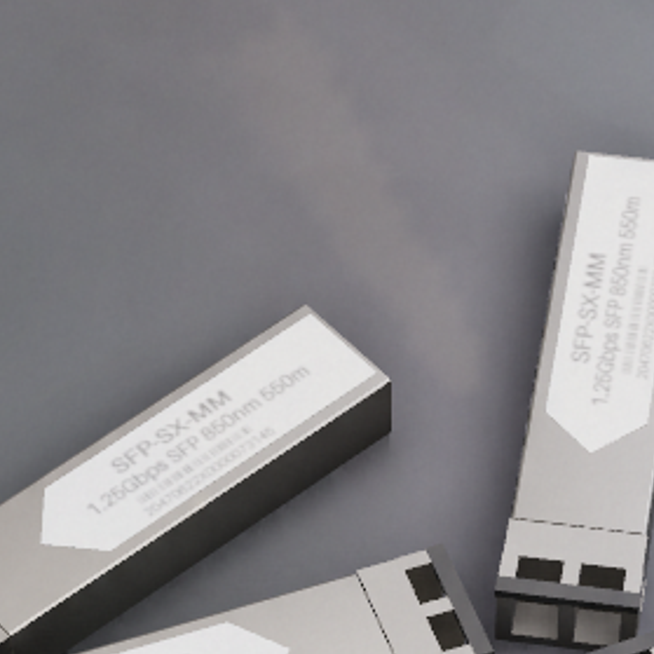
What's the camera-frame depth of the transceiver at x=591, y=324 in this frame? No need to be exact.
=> Maybe 21in.
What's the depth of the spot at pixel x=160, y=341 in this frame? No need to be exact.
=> Maybe 22in.
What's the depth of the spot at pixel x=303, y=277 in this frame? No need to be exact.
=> Maybe 22in.
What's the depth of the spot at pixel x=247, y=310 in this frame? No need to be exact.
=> Maybe 22in.
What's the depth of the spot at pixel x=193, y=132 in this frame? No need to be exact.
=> Maybe 22in.
